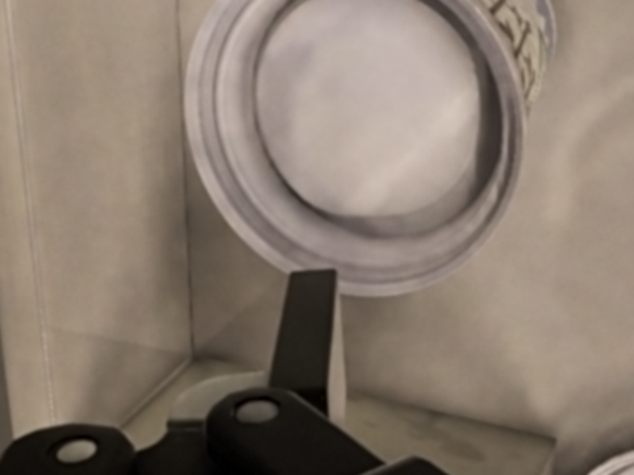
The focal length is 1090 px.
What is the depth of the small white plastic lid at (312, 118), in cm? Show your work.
True size ~ 9.0 cm
Opposite edges: (185, 118), (523, 118)
Size in pixels = 523 - 185 = 338 px
Depth = focal length * true size / size in pixels = 1090 * 9.0 / 338 = 29.0 cm
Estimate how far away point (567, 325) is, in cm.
41.8
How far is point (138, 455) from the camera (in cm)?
12.0
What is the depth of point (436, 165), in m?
0.29
